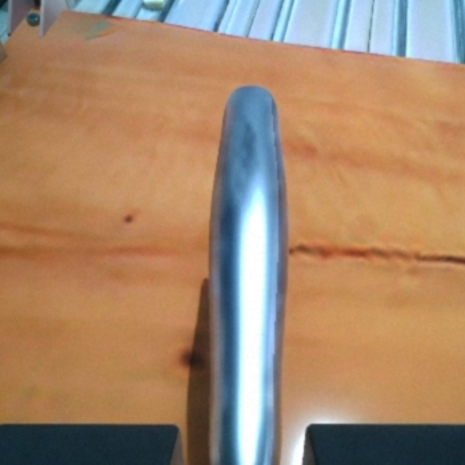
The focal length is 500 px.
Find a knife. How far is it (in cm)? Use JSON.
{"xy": [257, 161], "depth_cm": 14.2}
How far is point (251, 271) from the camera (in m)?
0.124
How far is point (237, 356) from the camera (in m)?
0.116
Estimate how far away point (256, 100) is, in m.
0.160
